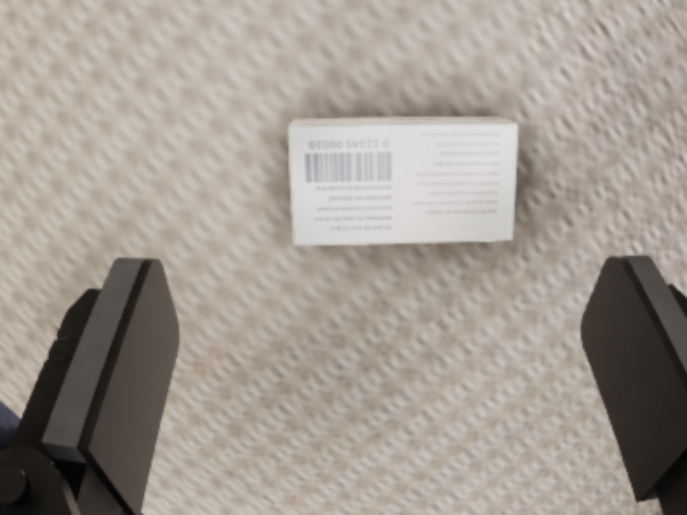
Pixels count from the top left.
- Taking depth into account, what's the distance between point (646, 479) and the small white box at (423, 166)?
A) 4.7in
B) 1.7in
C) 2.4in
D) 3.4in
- D) 3.4in
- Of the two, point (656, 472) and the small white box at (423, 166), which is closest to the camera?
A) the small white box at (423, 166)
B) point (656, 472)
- B) point (656, 472)
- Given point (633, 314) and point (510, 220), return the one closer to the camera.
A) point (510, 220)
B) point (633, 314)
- B) point (633, 314)
